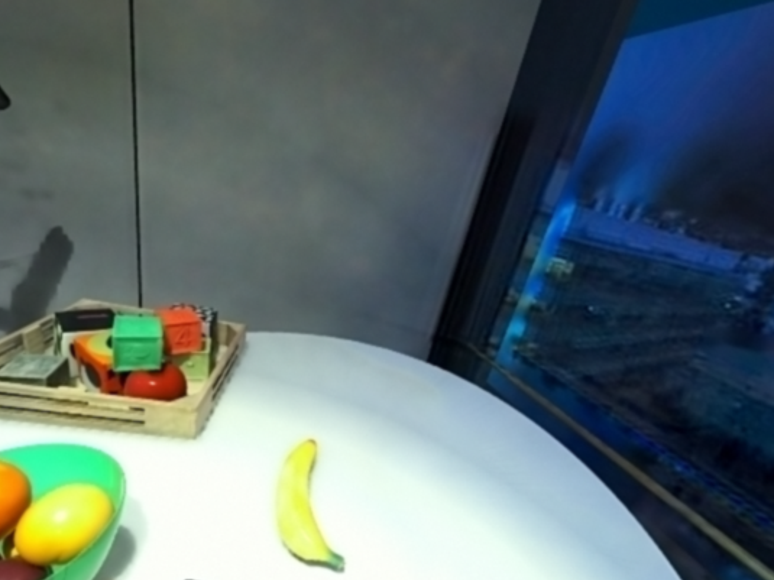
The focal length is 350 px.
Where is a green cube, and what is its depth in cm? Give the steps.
Location: (133, 333)
Opposite edges: (137, 316), (137, 370)
Size in the image = 370 − 316 = 54 px
Real size ≈ 7.3 cm
Depth = focal length × real size ÷ size in the image = 350 × 7.3 ÷ 54 = 47.3 cm
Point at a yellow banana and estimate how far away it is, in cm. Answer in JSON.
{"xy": [300, 521], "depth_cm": 36.4}
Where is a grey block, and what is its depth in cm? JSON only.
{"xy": [35, 366], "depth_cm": 45.8}
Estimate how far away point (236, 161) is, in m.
0.893
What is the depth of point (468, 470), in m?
0.542
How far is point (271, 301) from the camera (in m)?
1.086
